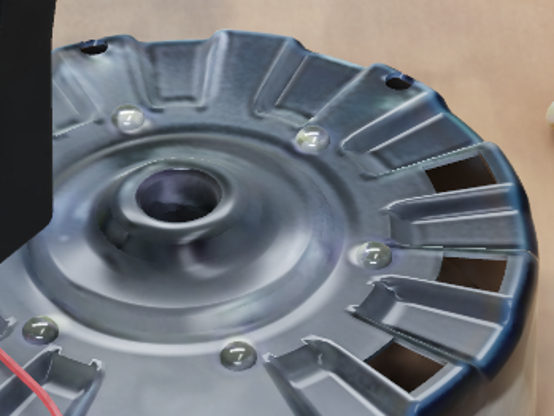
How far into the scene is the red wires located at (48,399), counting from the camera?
669 millimetres

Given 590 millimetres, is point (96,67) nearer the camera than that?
no

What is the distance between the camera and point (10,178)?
493 millimetres

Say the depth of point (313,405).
677 millimetres

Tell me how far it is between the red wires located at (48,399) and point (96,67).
107 millimetres

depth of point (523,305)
695 millimetres

